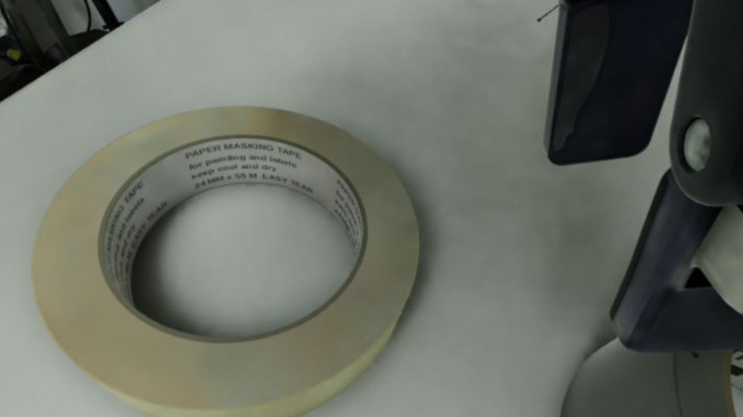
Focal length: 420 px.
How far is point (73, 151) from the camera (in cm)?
17.4
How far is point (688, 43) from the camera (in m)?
0.039
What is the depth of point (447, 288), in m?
0.155
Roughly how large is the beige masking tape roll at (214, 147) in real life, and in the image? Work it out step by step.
Actual size ≈ 11.4 cm
Edges: (122, 401), (330, 124)
Apparent size = sqrt((330 - 122)^2 + (401 - 124)^2) = 346 px
